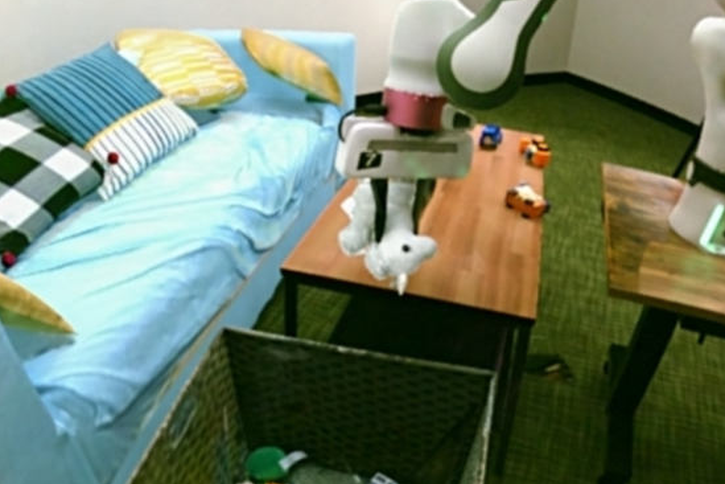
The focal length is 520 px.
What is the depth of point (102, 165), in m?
1.105
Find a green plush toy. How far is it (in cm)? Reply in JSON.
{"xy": [256, 462], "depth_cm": 105.0}
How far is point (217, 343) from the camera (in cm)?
92.4
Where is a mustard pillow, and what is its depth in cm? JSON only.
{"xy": [260, 46], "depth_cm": 154.6}
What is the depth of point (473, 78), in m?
0.515
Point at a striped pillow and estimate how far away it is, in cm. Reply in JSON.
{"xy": [91, 101], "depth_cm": 114.3}
